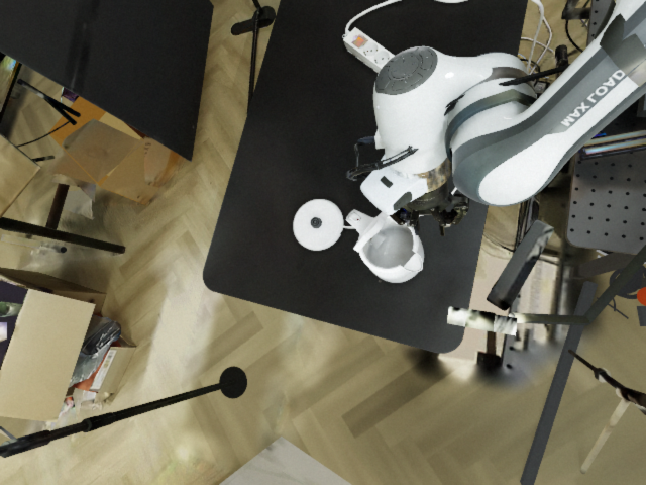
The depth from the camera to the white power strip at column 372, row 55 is 101.4cm.
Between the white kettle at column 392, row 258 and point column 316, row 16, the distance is 76.1cm.
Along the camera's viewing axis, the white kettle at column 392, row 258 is 89.3cm out.
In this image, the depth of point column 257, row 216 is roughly 104.2cm.
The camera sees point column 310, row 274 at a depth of 96.8cm.
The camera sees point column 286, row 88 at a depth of 109.7cm.
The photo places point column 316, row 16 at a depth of 111.6cm.
